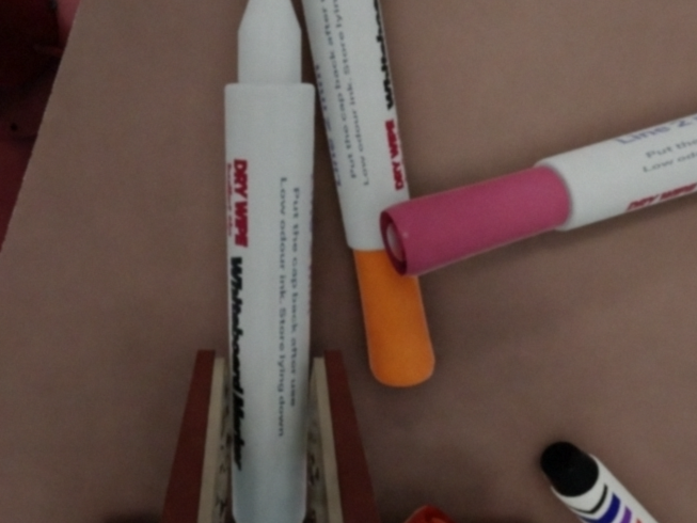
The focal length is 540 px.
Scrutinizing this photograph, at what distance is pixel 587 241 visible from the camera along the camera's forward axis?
0.152 m

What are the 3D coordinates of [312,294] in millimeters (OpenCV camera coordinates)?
(-11, 8, 145)

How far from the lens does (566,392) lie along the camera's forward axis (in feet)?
0.543

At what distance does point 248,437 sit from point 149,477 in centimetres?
6.8

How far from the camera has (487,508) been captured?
0.572ft

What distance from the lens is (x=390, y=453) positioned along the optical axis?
16.4 cm

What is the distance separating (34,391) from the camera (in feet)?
0.463

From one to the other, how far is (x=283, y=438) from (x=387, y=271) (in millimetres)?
45

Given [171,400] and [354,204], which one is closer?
[354,204]

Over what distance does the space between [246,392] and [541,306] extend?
0.089 metres

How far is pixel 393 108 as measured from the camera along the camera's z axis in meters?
0.121

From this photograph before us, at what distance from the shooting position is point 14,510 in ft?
0.497

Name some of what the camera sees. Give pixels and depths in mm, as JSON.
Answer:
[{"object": "white marker", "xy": [284, 205], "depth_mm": 94}]

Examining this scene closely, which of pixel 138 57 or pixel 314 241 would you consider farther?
pixel 314 241

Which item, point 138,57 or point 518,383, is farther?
point 518,383

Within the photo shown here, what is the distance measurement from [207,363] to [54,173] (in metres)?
0.066

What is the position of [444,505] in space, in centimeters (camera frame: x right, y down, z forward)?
(2.6, 7.3, 17.2)

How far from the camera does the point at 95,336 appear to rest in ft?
0.456
